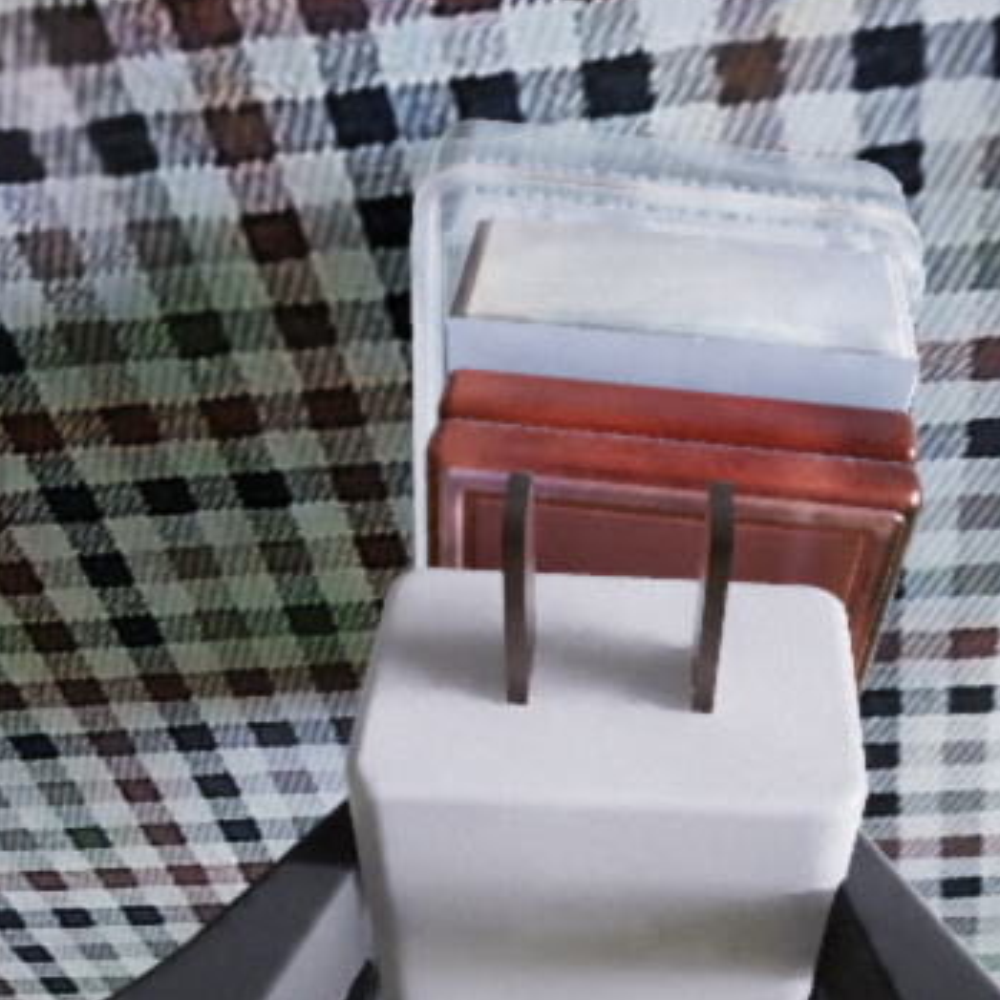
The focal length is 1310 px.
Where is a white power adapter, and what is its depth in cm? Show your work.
Position in the image: (557, 912)
Endpoints: (347, 786), (862, 808)
Apparent size = sqrt((862 - 347)^2 + (808 - 786)^2) = 515 px
Actual size ≈ 3.4 cm
Depth = focal length * actual size / apparent size = 1310 * 3.4 / 515 = 8.6 cm
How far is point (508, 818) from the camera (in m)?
0.087
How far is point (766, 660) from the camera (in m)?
0.095
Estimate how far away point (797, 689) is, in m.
0.093
